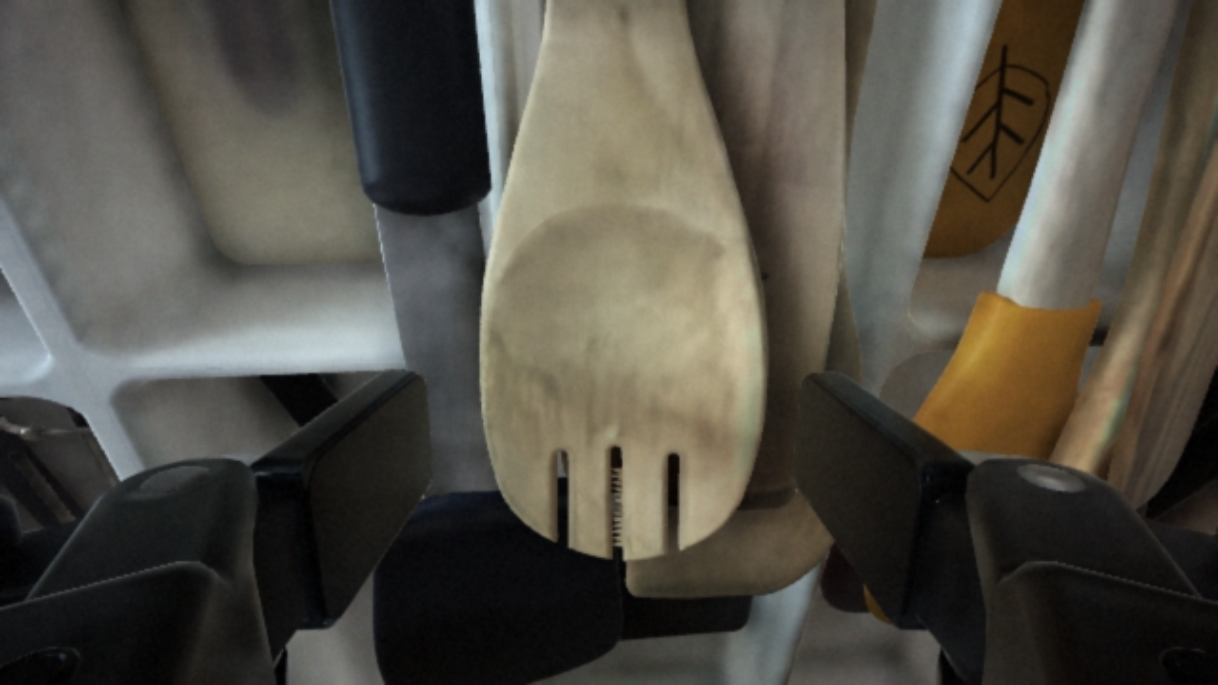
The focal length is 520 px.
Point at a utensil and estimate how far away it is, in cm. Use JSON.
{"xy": [1062, 242], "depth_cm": 11.3}
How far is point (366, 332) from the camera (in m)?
0.124
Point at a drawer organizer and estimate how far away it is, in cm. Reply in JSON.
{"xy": [16, 179], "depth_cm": 9.7}
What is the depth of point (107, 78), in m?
0.113
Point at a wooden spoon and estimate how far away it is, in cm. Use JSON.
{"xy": [615, 307], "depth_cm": 10.6}
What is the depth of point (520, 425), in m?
0.111
